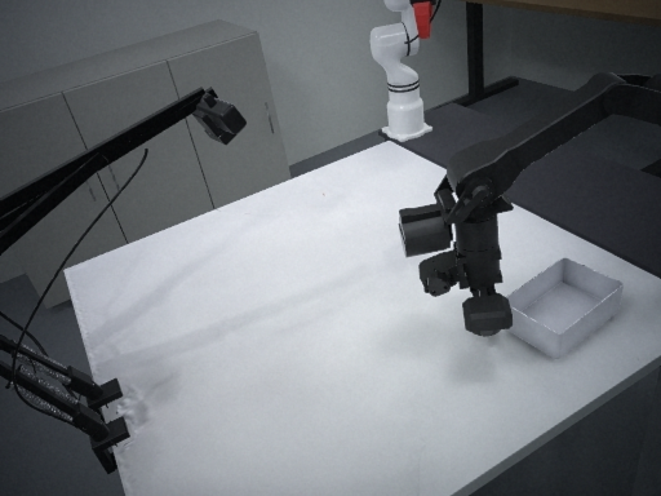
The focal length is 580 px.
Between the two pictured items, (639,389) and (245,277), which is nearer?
(245,277)

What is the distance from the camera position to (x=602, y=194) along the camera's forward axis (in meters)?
1.15

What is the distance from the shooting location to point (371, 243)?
3.800ft

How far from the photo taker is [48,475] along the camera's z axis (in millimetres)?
1738

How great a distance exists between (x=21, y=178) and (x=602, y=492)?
2128mm

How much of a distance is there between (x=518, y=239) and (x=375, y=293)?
11.78 inches

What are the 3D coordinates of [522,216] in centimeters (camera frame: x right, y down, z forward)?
(38.3, -6.3, 115.0)

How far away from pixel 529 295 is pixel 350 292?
30.7cm

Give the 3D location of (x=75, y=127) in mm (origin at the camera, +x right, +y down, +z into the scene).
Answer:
(-952, -451, 2152)

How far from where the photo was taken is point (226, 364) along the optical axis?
3.078ft

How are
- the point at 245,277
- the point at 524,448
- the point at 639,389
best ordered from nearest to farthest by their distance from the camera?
the point at 524,448 < the point at 245,277 < the point at 639,389

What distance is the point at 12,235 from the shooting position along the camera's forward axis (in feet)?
2.12

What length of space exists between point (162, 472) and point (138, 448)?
62 mm

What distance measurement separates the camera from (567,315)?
0.90 metres

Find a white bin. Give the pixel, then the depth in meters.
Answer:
[588, 292], 0.930 meters

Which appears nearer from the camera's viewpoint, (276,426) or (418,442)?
(418,442)

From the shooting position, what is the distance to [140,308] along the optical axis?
1.11m

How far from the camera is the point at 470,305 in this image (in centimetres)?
76.9
